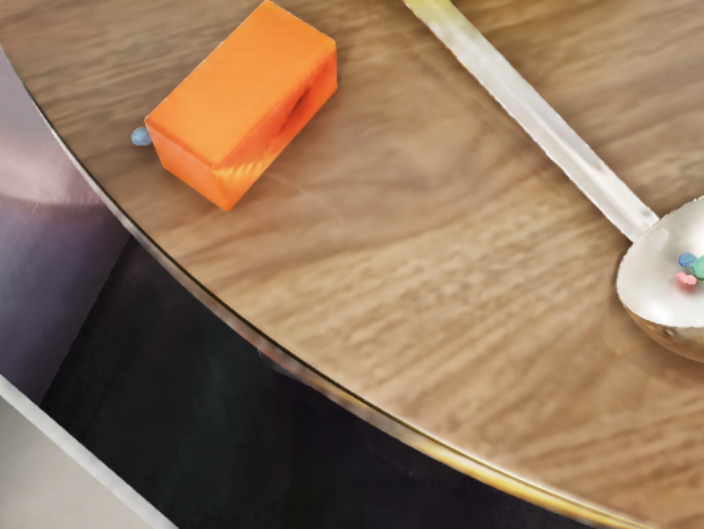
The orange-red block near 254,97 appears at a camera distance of 291 mm.
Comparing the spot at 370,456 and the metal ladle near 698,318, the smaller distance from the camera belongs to the metal ladle near 698,318.
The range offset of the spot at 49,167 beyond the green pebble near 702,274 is 786 mm.
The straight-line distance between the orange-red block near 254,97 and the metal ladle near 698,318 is 152 mm.
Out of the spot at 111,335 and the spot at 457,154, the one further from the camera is the spot at 111,335.
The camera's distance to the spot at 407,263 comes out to 304 mm.
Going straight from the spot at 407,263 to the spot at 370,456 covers 1054 mm.
